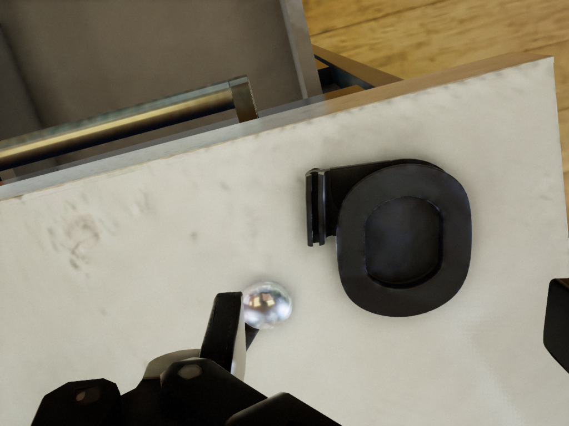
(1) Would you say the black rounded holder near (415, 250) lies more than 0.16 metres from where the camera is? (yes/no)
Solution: Yes.
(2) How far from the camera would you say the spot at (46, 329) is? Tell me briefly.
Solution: Depth: 0.238 metres.
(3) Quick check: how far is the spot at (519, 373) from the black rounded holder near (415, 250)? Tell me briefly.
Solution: Approximately 0.088 metres.
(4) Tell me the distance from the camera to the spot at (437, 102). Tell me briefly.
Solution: Somewhere near 0.215 metres.
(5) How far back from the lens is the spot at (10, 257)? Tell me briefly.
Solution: Somewhere near 0.227 metres.
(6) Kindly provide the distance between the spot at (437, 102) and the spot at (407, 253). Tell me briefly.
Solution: Somewhere around 0.060 metres.
